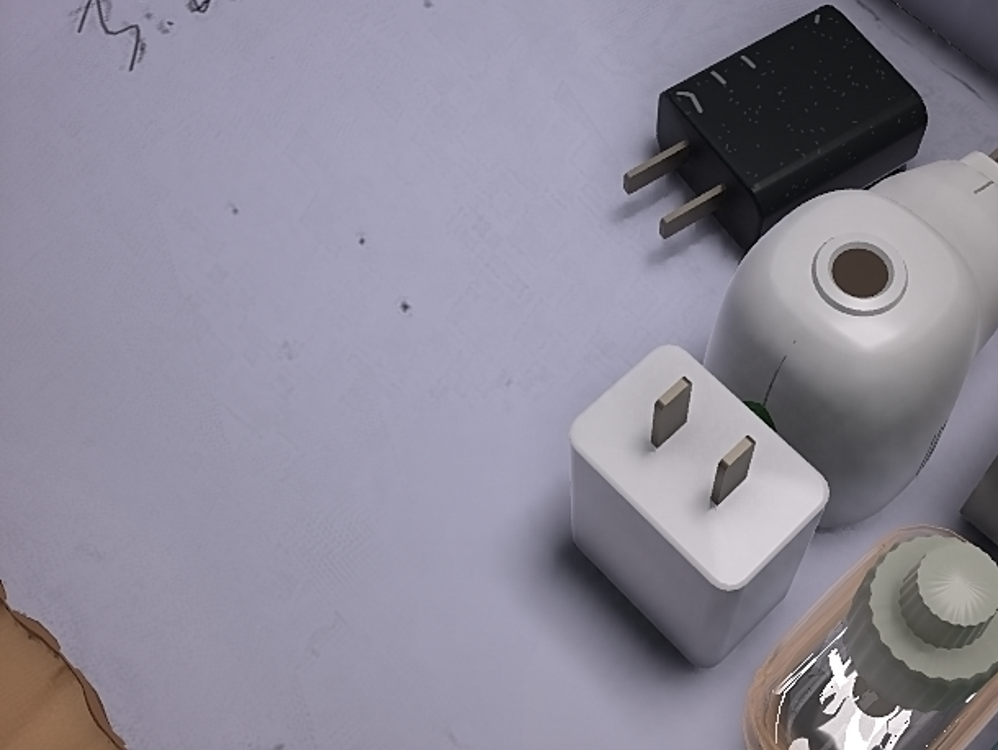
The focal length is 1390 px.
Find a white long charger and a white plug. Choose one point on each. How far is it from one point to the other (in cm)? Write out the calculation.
White long charger: pixel (746, 529), depth ≈ 19.8 cm
White plug: pixel (833, 367), depth ≈ 20.5 cm
Gap across the image ≈ 2.6 cm
Depth gap = 20.5 − 19.8 = 0.7 cm
Straight-line distance = √(gap across the image² + depth gap²) = √(2.6² + 0.7²) = 2.7 cm
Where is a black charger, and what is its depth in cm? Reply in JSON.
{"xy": [854, 105], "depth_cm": 26.8}
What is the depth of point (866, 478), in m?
0.228
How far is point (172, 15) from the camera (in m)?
0.301
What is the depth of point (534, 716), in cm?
23.0
